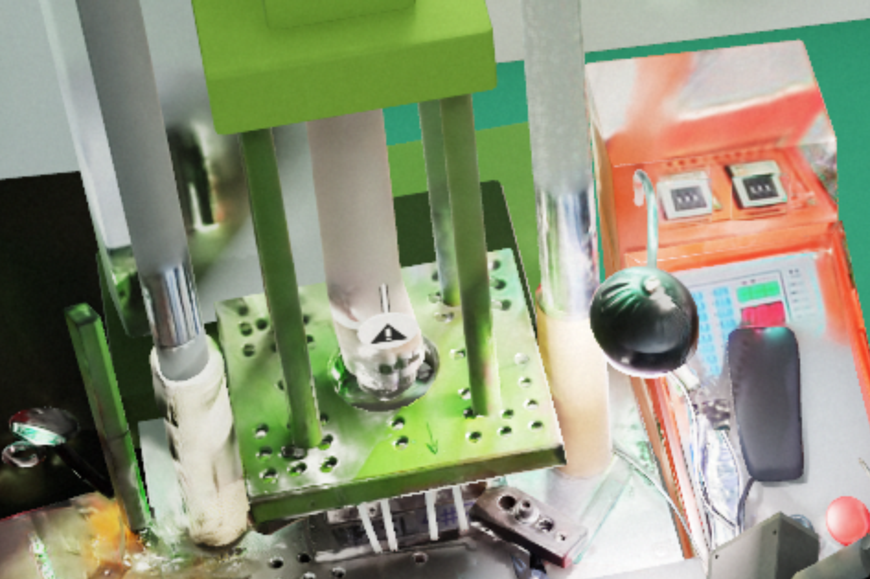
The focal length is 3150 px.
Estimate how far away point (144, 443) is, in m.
2.820
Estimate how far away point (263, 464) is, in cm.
259.7
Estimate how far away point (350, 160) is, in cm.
242.4
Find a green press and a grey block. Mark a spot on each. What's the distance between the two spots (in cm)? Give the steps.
Green press: pixel (458, 405), depth ~ 262.5 cm
Grey block: pixel (552, 541), depth ~ 268.4 cm
Offset in the image plane ~ 13.7 cm
Depth offset = 268.4 - 262.5 = 5.9 cm
Straight-line distance = sqrt(offset in the image plane**2 + depth offset**2) = sqrt(13.7**2 + 5.9**2) = 14.9 cm
